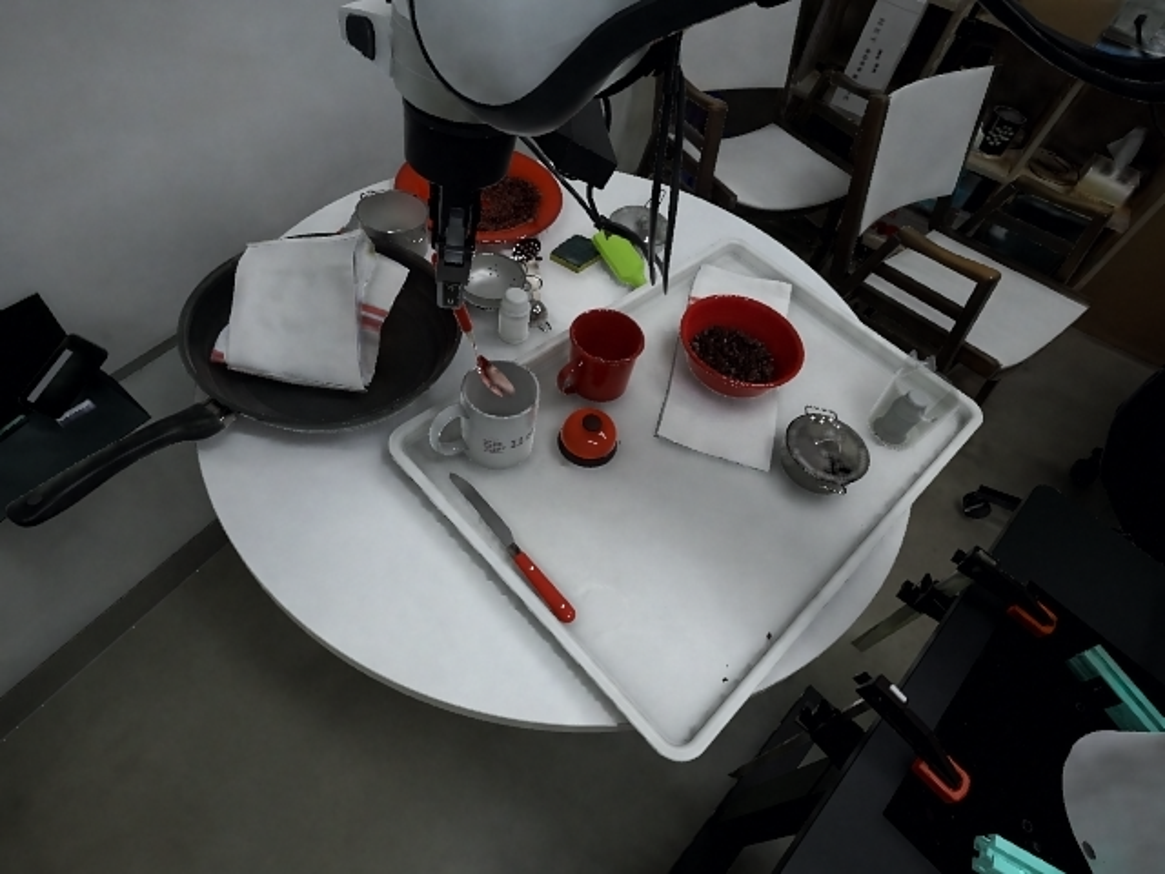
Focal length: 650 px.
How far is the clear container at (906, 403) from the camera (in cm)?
78.1
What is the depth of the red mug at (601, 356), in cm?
79.5
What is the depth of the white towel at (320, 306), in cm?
73.1
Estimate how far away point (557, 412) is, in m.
0.791
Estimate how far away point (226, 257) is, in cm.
99.1
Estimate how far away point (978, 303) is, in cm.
132.8
